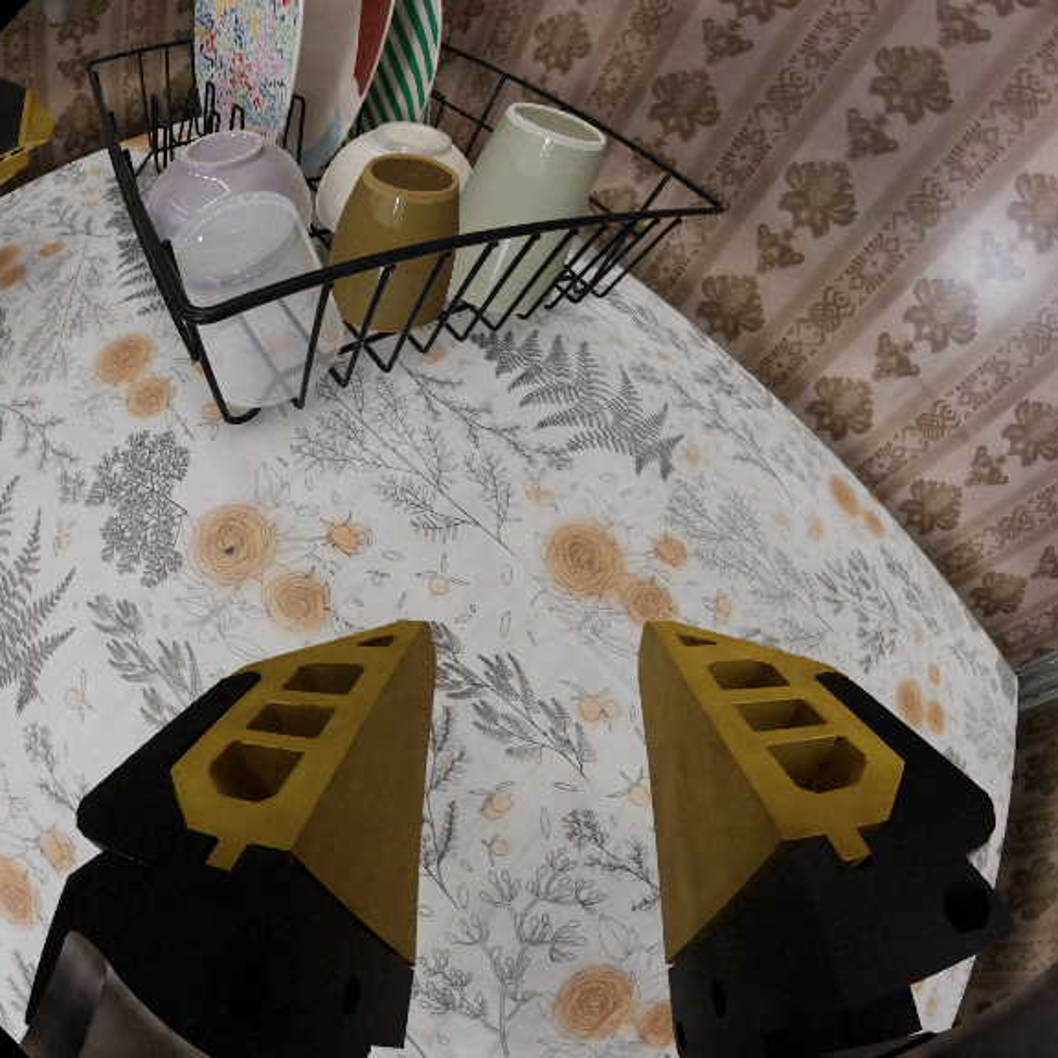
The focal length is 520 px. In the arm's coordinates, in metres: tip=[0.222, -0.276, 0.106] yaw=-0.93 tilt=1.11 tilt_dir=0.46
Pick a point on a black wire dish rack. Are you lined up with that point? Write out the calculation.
Black wire dish rack: pixel (171, 281)
Spot straight below the gripper: (437, 722)
Error right in the picture ≈ -0.117 m
Error up in the picture ≈ 0.091 m
Picture right, in the arm's axes = (cos(yaw), sin(yaw)) = (cos(-0.93), sin(-0.93)) = (0.598, -0.802)
Picture up, in the arm's axes = (-sin(yaw), cos(yaw)) = (0.802, 0.598)
Move = error right × picture right + error up × picture up = -0.117 × (0.598, -0.802) + 0.091 × (0.802, 0.598) = (0.003, 0.148) m
New position = tip + move = (0.222, -0.276) + (0.003, 0.148) = (0.225, -0.128) m
Distance to move = √(0.003² + 0.148²) = 0.148 m
Lined up (within 0.02 m)? 0.148 ≥ 0.02, so no
